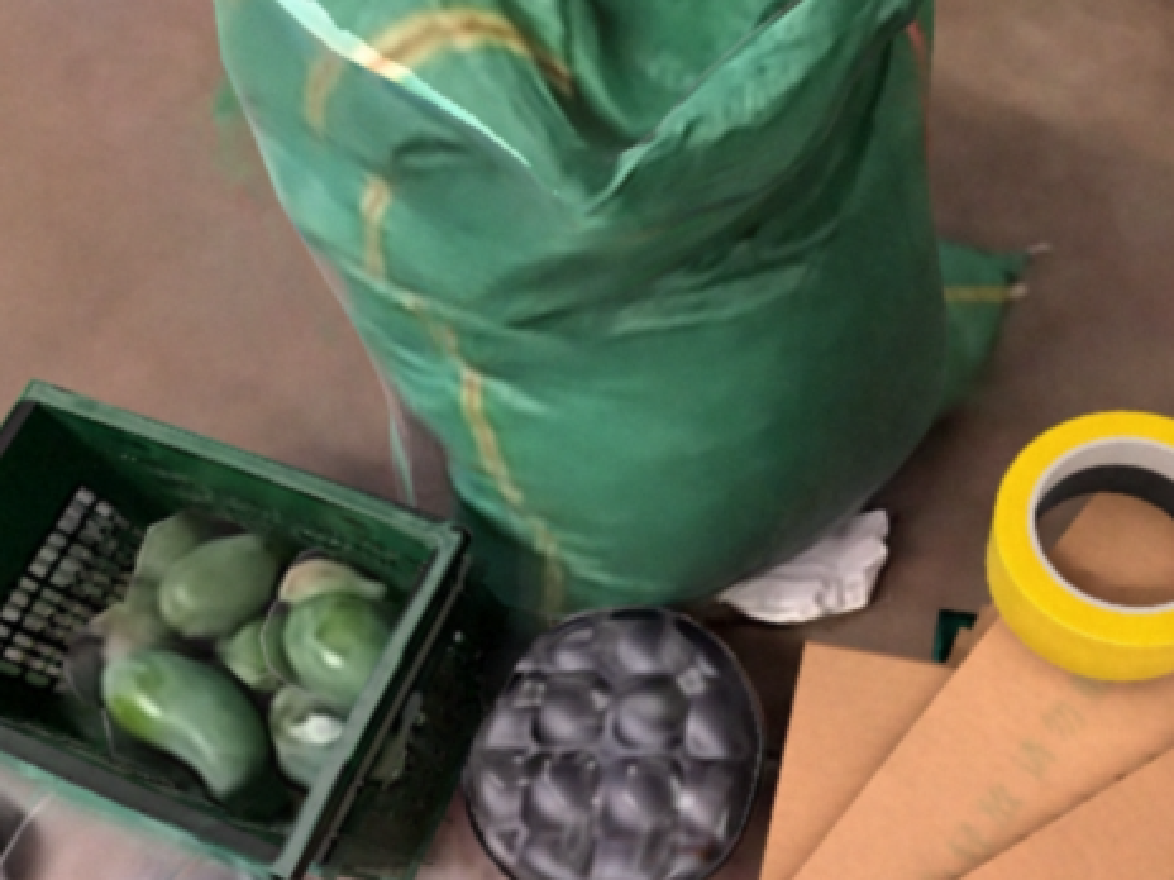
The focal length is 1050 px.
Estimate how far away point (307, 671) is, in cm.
108.8
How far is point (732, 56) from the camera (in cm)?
58.0
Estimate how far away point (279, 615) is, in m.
1.132
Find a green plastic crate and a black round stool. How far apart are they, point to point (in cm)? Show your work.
Green plastic crate: at (6, 539), depth ~ 115.0 cm
Black round stool: at (638, 706), depth ~ 104.6 cm
Difference across the image ~ 71.6 cm
Depth difference = 115.0 - 104.6 = 10.4 cm
Total distance = sqrt(difference across the image**2 + depth difference**2) = sqrt(71.6**2 + 10.4**2) = 72.4 cm
